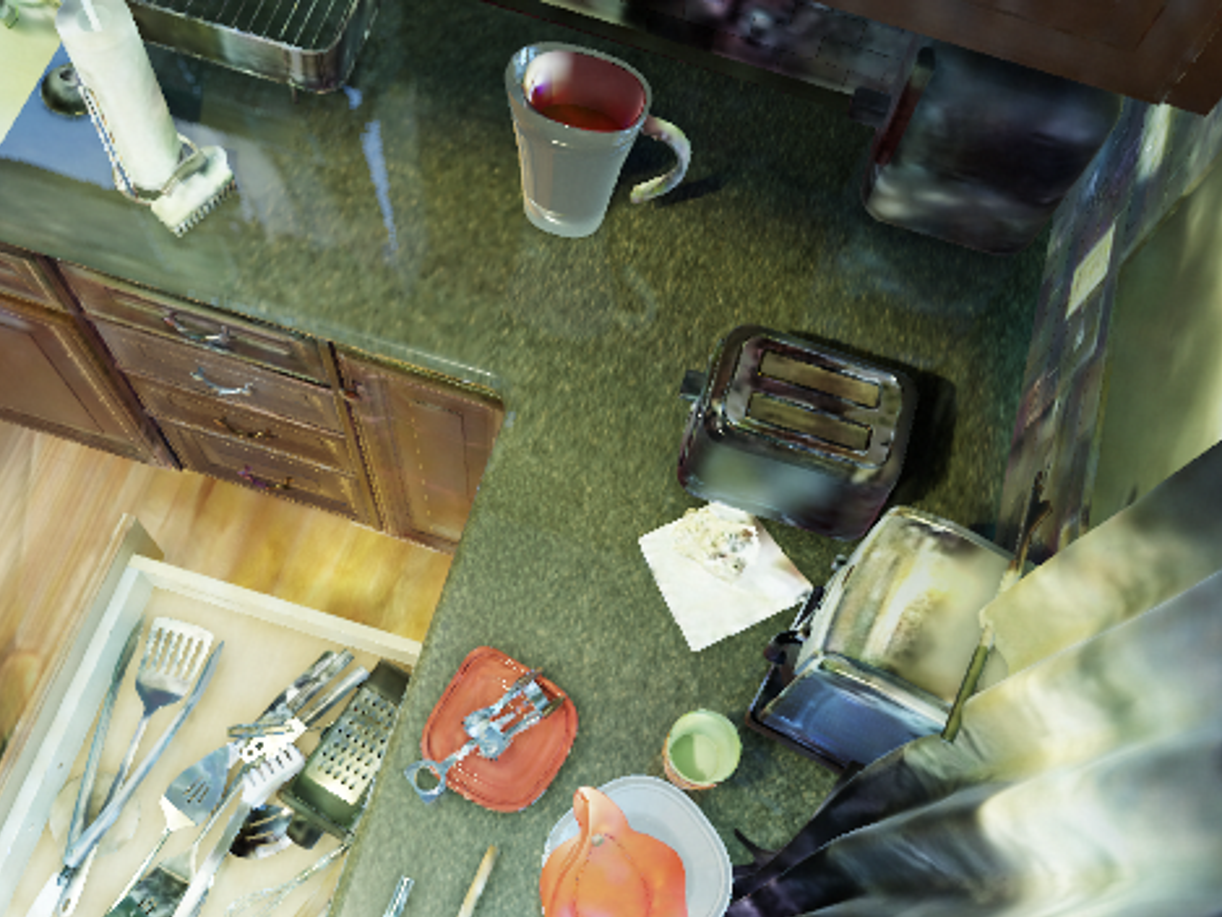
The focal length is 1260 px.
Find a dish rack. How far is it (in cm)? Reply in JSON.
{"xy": [225, 53], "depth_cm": 166.1}
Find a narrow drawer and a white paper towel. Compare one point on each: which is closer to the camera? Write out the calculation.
Narrow drawer: at (225, 420), depth ≈ 205.5 cm
White paper towel: at (730, 545), depth ≈ 151.4 cm
Comparison: 151.4 < 205.5
Answer: white paper towel
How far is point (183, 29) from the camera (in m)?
1.639
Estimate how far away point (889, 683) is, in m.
1.150
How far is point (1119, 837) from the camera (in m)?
0.834
